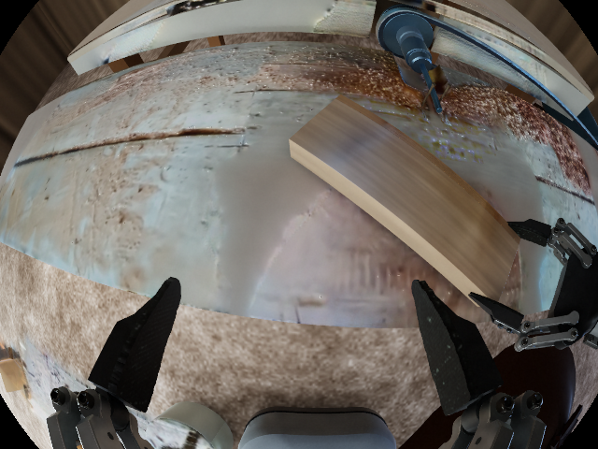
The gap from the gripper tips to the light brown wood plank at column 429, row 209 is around 5.3 inches.
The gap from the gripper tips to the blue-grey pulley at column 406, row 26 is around 16.1 inches.
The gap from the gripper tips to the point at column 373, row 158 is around 5.1 inches.
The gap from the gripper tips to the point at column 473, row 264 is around 6.3 inches.
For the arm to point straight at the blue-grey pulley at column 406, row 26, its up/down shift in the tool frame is 8.4 inches up.
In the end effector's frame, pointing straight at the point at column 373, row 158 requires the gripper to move up.
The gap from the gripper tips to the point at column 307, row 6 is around 17.1 inches.
